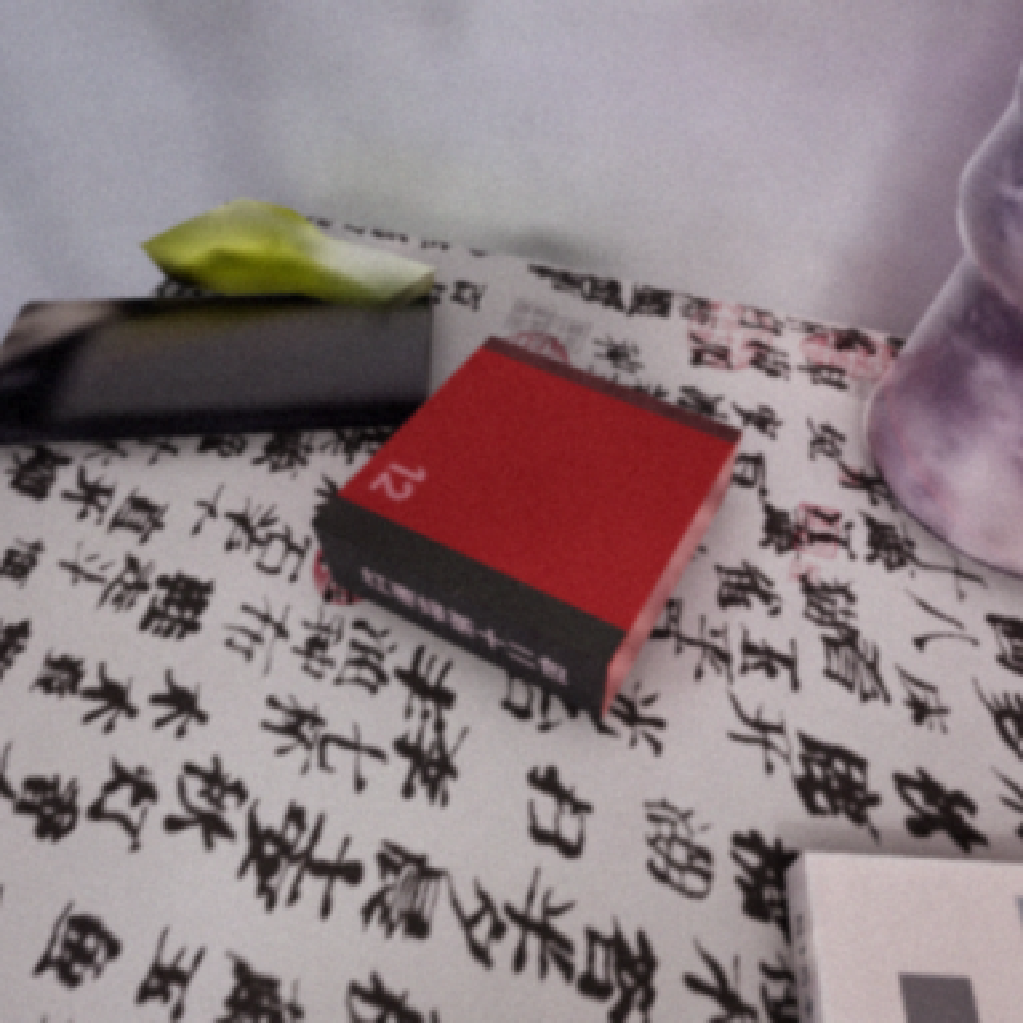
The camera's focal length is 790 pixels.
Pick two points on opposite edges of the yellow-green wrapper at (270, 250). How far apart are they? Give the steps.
Actual span ≈ 12.7 cm
Edges: (157, 235), (434, 274)
Span in pixels = √((434 - 157)² + (274 - 235)²) = 280 px
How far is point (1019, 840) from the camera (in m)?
0.214
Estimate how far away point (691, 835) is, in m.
0.211
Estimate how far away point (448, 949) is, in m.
0.192
